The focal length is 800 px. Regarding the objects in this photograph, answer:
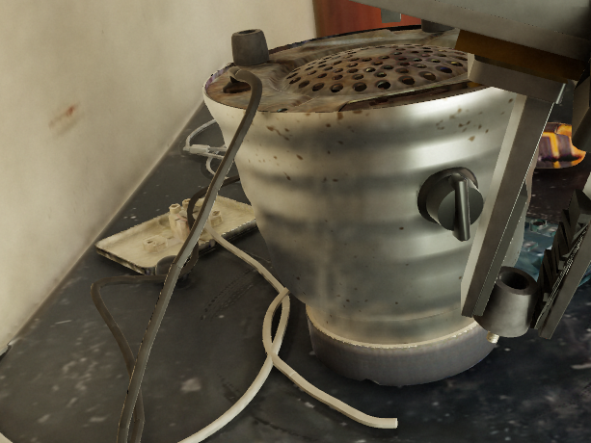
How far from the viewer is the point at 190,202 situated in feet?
2.060

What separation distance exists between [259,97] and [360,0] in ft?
0.451

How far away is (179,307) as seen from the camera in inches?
21.18

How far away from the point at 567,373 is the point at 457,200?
0.441 ft

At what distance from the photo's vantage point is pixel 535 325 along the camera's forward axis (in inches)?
10.47

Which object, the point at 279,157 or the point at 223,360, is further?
the point at 223,360

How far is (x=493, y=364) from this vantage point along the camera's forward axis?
432 mm

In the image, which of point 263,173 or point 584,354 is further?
point 584,354

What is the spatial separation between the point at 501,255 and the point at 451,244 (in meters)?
0.117

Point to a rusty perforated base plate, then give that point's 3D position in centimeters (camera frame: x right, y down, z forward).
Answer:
(279, 98), at (-0.8, -5.7, 37.4)

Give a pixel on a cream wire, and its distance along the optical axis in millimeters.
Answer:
(342, 409), 407 millimeters

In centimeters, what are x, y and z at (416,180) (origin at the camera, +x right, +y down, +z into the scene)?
(5.4, -1.8, 35.1)

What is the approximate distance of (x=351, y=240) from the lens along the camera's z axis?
1.221 ft

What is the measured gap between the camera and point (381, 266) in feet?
1.234

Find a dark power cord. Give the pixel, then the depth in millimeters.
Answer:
[198,224], 336 millimeters

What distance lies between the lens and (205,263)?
23.42 inches

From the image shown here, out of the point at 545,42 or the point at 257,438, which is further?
the point at 257,438

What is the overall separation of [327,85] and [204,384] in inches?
7.27

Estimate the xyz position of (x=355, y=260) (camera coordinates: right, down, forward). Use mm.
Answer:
(28, 18, 377)

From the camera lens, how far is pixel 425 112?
33.0 cm
